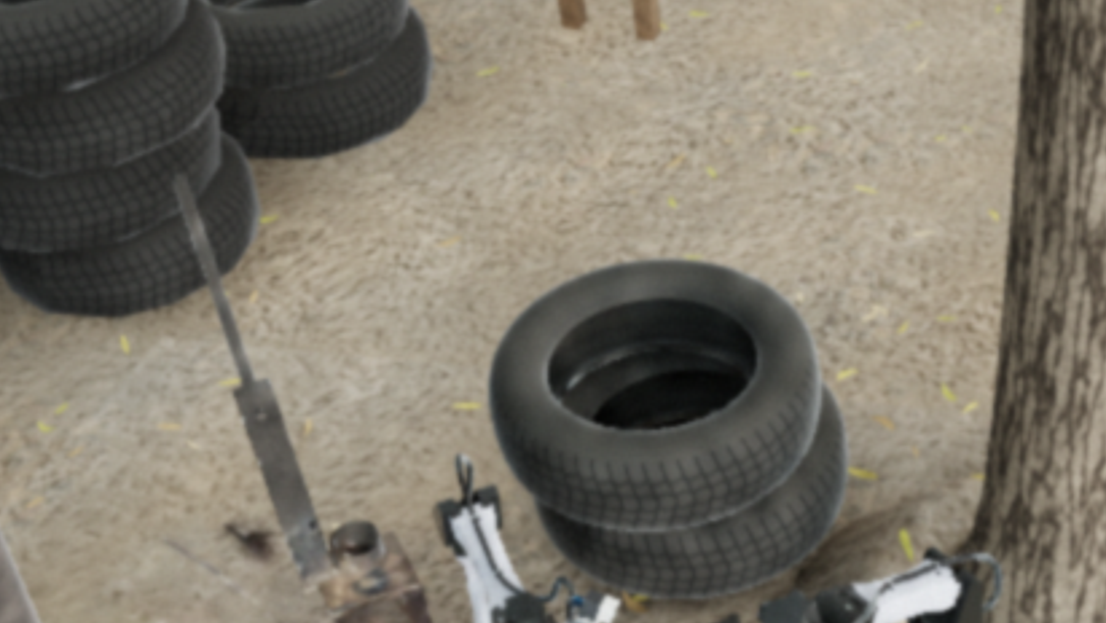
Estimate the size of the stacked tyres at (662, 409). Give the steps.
Real size ≈ 65.7 cm
Edge pixels: (607, 266), (733, 593)
Size in the image = √((733 - 607)² + (593 - 266)²) = 350 px
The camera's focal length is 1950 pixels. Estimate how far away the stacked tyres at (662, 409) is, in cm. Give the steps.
Distance from the camera = focal length × real size / size in the image = 1950 × 65.7 / 350 = 366.0 cm
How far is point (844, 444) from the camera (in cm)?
356.1
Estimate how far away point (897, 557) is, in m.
3.386
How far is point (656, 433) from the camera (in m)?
3.288
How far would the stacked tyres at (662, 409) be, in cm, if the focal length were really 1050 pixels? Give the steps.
Distance from the camera = focal length × real size / size in the image = 1050 × 65.7 / 350 = 197.1 cm
